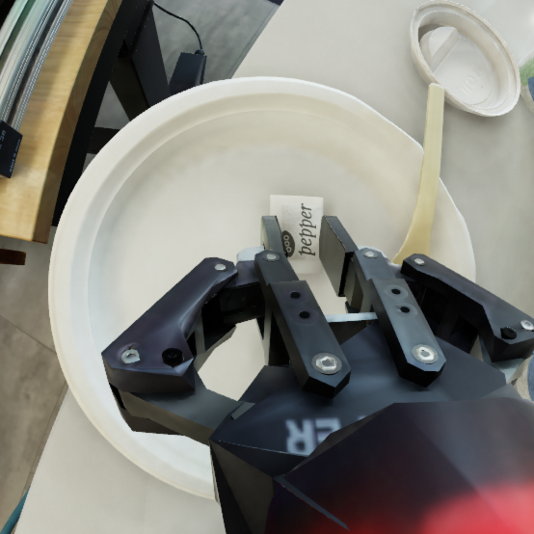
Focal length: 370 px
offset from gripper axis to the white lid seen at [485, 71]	156 mm to the right and 93 mm up
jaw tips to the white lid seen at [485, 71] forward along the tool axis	81 mm
